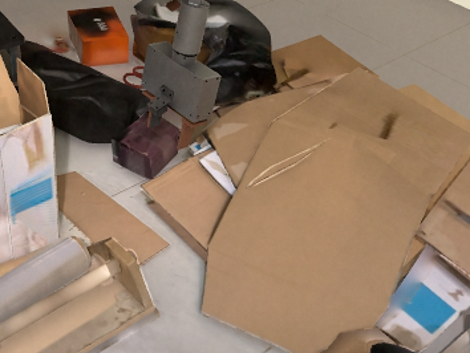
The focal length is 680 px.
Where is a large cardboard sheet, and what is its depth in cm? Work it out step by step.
Position in the image: (383, 149)
Edge pixels: (245, 172), (407, 254)
Apparent size = sqrt((407 - 245)^2 + (254 - 172)^2) = 182 px
Real size: about 37.5 cm
Depth = focal length * real size / apparent size = 680 * 37.5 / 182 = 140.1 cm
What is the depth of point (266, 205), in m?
1.452
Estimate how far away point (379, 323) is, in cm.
126.9
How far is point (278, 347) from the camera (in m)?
1.250
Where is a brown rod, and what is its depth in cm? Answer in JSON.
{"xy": [20, 319], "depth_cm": 119.0}
